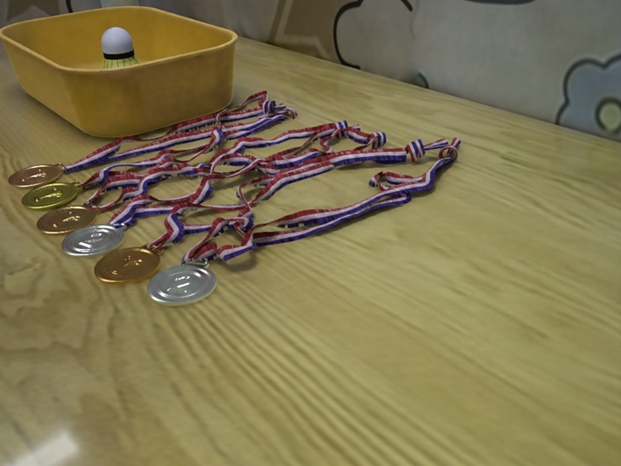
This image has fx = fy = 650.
[request] Of the silver medal @ x=170, y=286 and the point at x=380, y=395, which lies nearer to the camera?
Options: the point at x=380, y=395 | the silver medal @ x=170, y=286
[reply] the point at x=380, y=395
[request] Of the bronze medal @ x=53, y=221 and the striped medal ribbon @ x=106, y=153, which lies nearer to the camera?
Options: the bronze medal | the striped medal ribbon
[reply] the bronze medal
[request] Of the gold medal @ x=30, y=201 and the yellow plastic storage box @ x=149, y=100, which lies nearer to the camera?
Options: the yellow plastic storage box | the gold medal
[reply] the gold medal
[request] Of the point at x=393, y=331 and the point at x=205, y=238, which lies nearer to the camera?
Options: the point at x=205, y=238 | the point at x=393, y=331
[reply] the point at x=393, y=331
[request] Of the point at x=316, y=374 and the point at x=398, y=263, which lies nearer to the camera?
Options: the point at x=316, y=374 | the point at x=398, y=263
[reply] the point at x=316, y=374
[request] Of the point at x=421, y=238 and the point at x=580, y=33, which lies nearer to the camera?
Options: the point at x=580, y=33 | the point at x=421, y=238
[reply] the point at x=421, y=238
